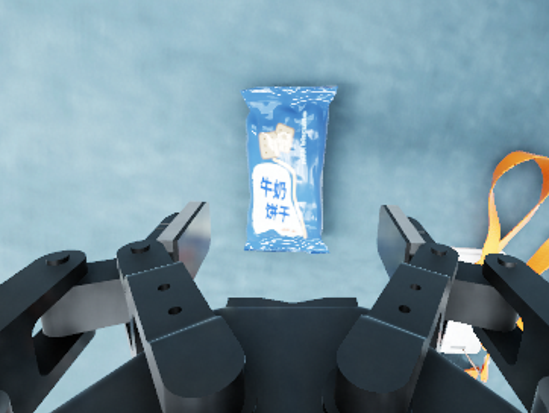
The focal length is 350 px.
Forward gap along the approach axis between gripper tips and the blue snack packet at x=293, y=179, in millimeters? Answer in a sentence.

Only counting the approach direction, the blue snack packet at x=293, y=179 is forward of the fingertip plane by 68 mm.

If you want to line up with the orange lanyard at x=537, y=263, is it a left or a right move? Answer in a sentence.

For alignment with the orange lanyard at x=537, y=263, the direction of travel is right.

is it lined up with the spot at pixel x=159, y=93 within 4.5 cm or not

no

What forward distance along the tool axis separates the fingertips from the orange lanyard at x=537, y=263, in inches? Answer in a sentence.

The approach-axis offset between the TCP and the orange lanyard at x=537, y=263 is 3.8 in.

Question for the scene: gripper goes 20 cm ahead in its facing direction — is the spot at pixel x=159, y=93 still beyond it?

no

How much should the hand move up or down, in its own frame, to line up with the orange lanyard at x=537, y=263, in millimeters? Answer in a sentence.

The up/down move of the end effector in its own frame that lines it up with the orange lanyard at x=537, y=263 is 85 mm down.

